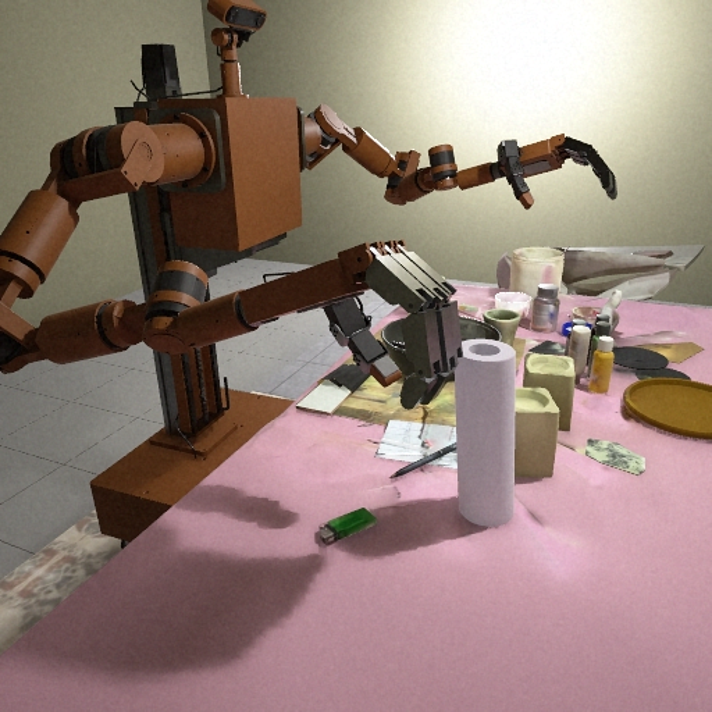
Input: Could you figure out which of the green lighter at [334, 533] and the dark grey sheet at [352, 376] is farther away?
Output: The dark grey sheet.
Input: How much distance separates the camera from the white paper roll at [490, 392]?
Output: 672 millimeters.
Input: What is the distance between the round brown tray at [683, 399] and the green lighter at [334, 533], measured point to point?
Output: 678 millimeters.
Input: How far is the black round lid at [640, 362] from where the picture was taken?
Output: 1179 millimeters.
